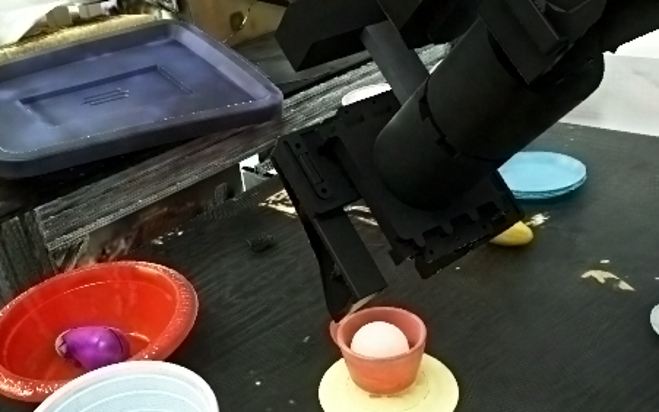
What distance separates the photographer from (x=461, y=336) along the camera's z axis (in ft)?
1.769

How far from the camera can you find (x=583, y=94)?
0.311 meters

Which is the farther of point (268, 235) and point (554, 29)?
point (268, 235)

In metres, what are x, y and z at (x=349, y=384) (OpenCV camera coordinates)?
(0.013, 0.129, 0.488)

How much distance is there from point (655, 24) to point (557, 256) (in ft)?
1.241

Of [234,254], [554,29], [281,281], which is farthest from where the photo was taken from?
[234,254]

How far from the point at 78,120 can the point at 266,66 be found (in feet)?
1.042

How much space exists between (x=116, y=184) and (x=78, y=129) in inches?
2.78

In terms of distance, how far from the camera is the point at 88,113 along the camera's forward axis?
765 millimetres

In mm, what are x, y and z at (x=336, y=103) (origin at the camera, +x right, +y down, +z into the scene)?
(3, -132, 943)

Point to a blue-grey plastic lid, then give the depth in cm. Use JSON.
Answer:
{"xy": [126, 103], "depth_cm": 79.7}

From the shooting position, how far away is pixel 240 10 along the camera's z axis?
110.7 centimetres

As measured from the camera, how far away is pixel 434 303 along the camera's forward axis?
582 millimetres

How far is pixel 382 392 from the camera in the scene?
0.466 meters

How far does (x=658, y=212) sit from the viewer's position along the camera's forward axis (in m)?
0.681

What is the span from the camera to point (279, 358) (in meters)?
0.530

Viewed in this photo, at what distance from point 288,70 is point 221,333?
1.578ft
